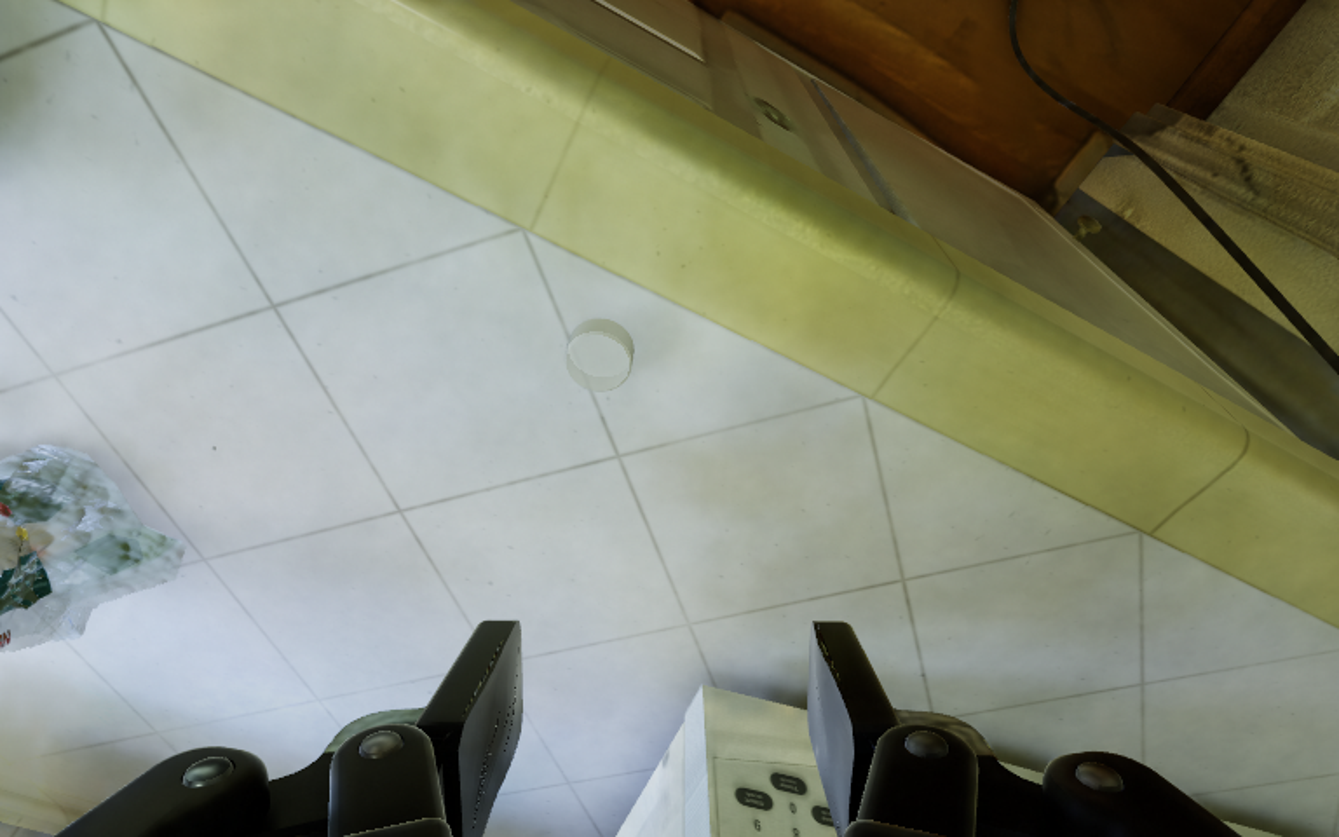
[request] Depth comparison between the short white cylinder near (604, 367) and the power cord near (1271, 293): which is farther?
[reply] the power cord
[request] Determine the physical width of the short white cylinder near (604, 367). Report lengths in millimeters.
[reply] 26 millimetres
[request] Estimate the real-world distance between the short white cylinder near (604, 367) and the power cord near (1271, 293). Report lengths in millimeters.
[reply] 533 millimetres
